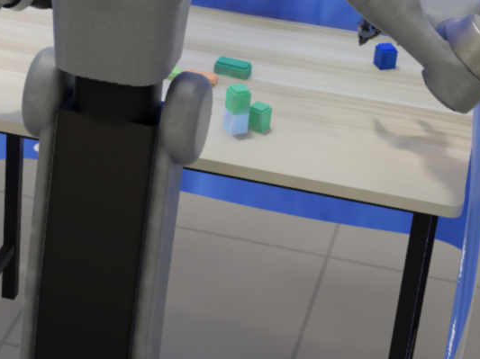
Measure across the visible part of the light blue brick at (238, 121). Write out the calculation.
Actual size: about 4.3 cm
Opposite edges: (223, 120), (248, 123)
Apparent size = sqrt((248 - 223)^2 + (123 - 120)^2) = 25 px
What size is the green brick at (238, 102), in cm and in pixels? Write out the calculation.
Actual size: about 5.2 cm
Opposite edges: (238, 83), (238, 114)
Apparent size = 114 - 83 = 31 px
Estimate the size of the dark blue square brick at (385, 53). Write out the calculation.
Actual size: about 5.2 cm
Opposite edges: (383, 70), (387, 43)
Apparent size = sqrt((387 - 383)^2 + (70 - 43)^2) = 27 px
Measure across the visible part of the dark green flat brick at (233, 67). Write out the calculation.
Actual size: about 6.9 cm
Opposite edges: (214, 63), (251, 71)
Apparent size = sqrt((251 - 214)^2 + (71 - 63)^2) = 38 px
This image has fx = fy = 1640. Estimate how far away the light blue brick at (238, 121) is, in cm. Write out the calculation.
Distance = focal length * actual size / apparent size = 1640 * 4.3 / 25 = 282.1 cm
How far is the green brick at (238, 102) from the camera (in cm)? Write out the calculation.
Distance = focal length * actual size / apparent size = 1640 * 5.2 / 31 = 275.1 cm
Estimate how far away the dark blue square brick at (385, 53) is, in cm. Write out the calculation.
Distance = focal length * actual size / apparent size = 1640 * 5.2 / 27 = 315.9 cm
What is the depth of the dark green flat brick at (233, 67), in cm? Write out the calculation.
Distance = focal length * actual size / apparent size = 1640 * 6.9 / 38 = 297.8 cm
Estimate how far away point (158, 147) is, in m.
2.465
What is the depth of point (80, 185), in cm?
249.6
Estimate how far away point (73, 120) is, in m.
2.467
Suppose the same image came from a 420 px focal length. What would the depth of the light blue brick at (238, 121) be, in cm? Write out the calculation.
Distance = focal length * actual size / apparent size = 420 * 4.3 / 25 = 72.2 cm
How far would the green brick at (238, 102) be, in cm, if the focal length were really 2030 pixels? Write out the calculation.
Distance = focal length * actual size / apparent size = 2030 * 5.2 / 31 = 340.5 cm
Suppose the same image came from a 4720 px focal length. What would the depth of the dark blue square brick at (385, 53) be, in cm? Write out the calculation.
Distance = focal length * actual size / apparent size = 4720 * 5.2 / 27 = 909.0 cm
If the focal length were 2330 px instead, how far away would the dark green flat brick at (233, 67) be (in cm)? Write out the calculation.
Distance = focal length * actual size / apparent size = 2330 * 6.9 / 38 = 423.1 cm
